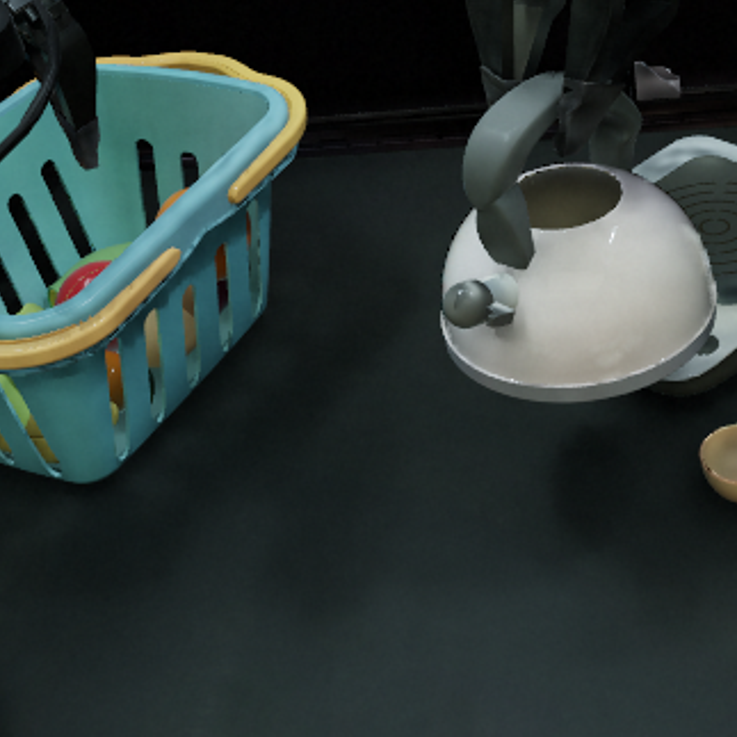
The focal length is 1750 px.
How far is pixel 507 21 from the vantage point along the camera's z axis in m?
0.73

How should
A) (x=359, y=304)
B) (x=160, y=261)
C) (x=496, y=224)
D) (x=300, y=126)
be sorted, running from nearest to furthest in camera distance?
(x=496, y=224)
(x=160, y=261)
(x=300, y=126)
(x=359, y=304)

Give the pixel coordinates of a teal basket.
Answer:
(181,240)

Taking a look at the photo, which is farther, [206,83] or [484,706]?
[206,83]

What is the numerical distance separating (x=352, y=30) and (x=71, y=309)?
37.9 cm

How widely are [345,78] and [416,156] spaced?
70 mm

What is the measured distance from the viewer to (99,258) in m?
1.00

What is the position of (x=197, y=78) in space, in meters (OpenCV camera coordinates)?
(-0.097, -0.163, 0.976)

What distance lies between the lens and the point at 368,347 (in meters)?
0.97

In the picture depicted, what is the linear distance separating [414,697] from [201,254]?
268mm

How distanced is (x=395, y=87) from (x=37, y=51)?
389 millimetres

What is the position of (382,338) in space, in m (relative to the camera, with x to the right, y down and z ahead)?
(0.008, -0.017, 0.979)

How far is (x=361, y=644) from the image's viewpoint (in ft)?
2.62

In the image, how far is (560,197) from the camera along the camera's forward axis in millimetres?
837

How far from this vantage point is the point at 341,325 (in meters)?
0.99

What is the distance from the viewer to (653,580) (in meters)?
0.80

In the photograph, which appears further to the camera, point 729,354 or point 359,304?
point 359,304

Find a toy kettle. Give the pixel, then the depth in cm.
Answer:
[621, 322], 74.3 cm

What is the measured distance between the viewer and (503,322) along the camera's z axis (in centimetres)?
73.0
